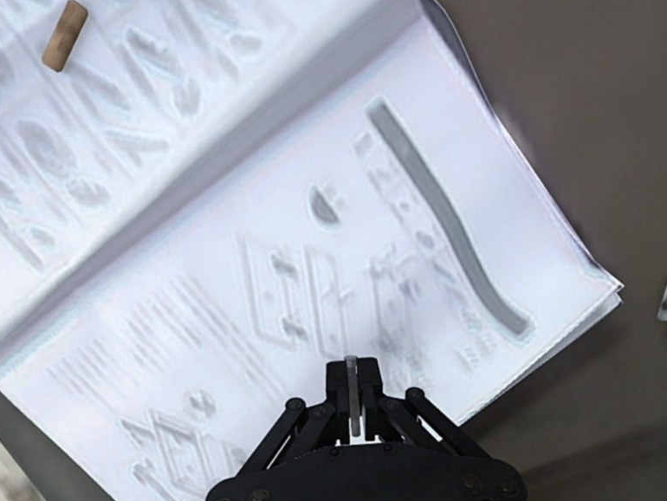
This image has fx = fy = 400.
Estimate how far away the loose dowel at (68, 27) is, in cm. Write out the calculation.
Actual size ≈ 3.0 cm
Edges: (50, 68), (79, 4)
Size in the image = √((79 - 50)² + (68 - 4)²) = 70 px
Distance from the camera = focal length × actual size / size in the image = 400 × 3.0 / 70 = 17.1 cm
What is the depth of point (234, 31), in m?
0.18
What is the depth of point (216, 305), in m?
0.21
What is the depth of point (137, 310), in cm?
20.8
